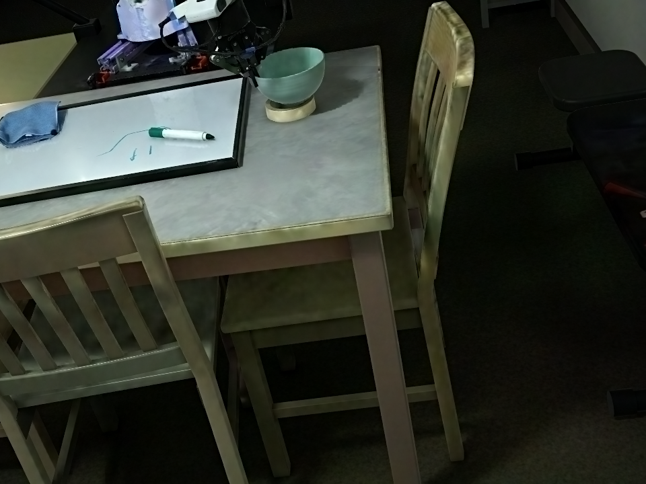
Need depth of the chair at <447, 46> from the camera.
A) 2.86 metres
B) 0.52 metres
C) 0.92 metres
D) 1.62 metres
D)
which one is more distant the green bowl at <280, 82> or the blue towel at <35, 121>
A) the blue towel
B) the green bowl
A)
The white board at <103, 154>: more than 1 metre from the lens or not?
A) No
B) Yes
B)
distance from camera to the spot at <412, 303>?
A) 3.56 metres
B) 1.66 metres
B)
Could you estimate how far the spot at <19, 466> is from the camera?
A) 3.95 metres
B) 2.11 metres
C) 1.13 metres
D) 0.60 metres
B)
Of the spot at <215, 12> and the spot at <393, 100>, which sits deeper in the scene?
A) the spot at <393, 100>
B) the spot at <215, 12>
A)
